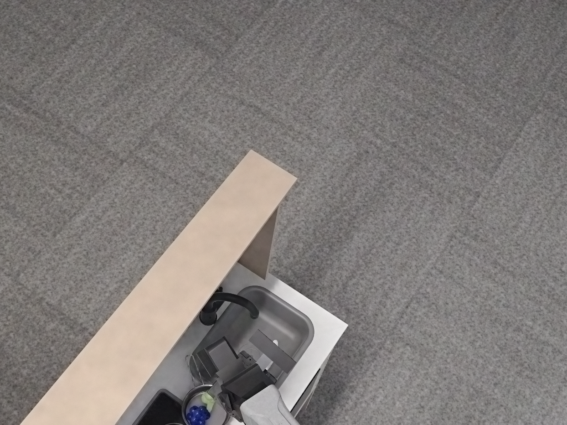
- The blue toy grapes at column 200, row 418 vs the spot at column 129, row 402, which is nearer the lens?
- The spot at column 129, row 402.
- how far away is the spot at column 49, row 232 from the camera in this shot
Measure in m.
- Around 2.54m.
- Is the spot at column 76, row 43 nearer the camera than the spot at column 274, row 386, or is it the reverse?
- The spot at column 274, row 386.
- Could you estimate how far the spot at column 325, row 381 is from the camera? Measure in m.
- Around 2.40m.
